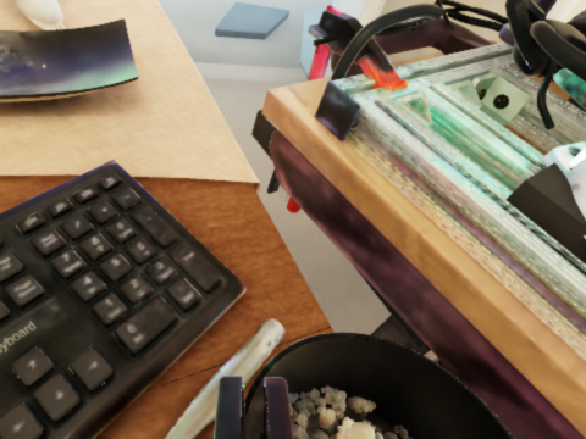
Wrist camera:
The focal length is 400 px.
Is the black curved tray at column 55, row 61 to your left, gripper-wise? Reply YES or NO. YES
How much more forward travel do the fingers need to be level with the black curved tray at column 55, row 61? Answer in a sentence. Only counting the approach direction, the black curved tray at column 55, row 61 is forward of the fingertip plane by 29.3 cm.
